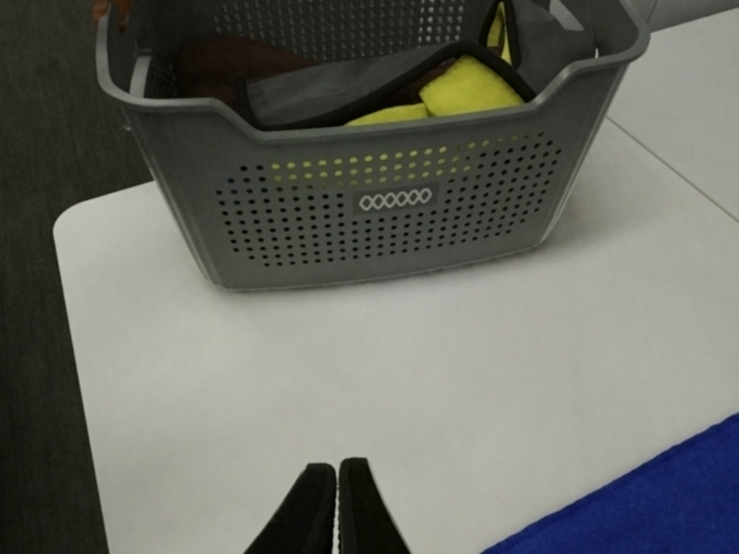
Aiming the tool tip at point [385, 117] without moving forward requires 2 cm to the right and 9 cm up.
In the wrist camera view, aligning the jaws with the grey perforated basket at [189, 166] takes a move of 11 cm to the left and 6 cm up.
As far as I can tell, point [377, 308] is 45 cm from the camera.
